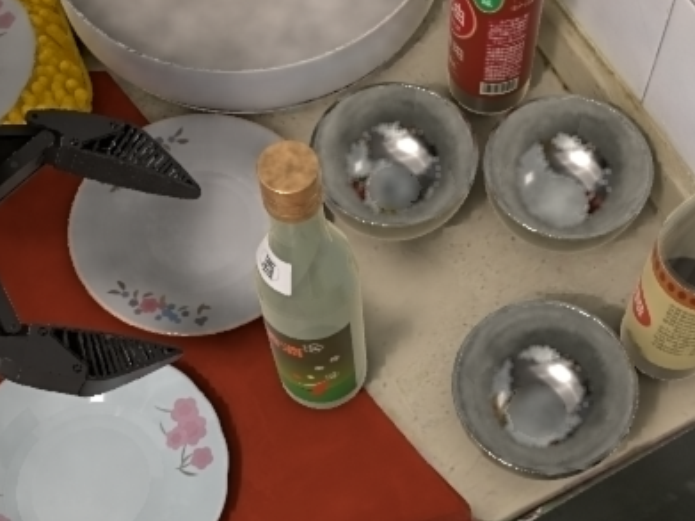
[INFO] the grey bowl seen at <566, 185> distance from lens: 78.9 centimetres
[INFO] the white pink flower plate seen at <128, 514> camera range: 69.7 centimetres
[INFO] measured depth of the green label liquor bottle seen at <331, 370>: 66.5 centimetres
